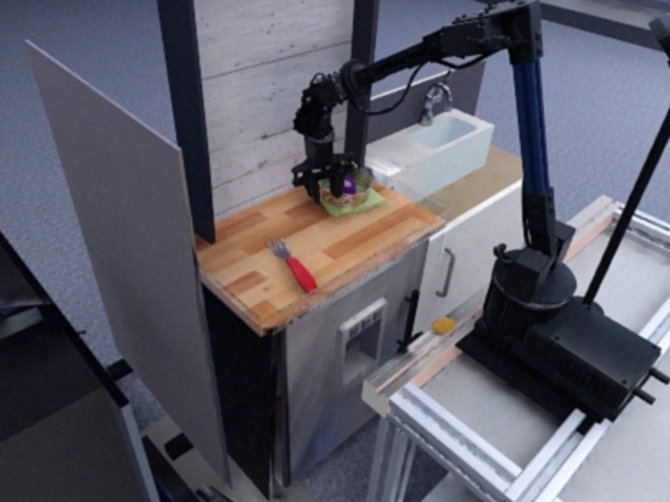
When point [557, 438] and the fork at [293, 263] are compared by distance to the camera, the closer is point [557, 438].
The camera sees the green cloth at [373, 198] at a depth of 0.939 meters.
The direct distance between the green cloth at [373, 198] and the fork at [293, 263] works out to 0.225 meters.
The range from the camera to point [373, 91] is 2.652 meters.
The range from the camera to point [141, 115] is 2.326 meters.
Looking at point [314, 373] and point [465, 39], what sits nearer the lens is point [465, 39].
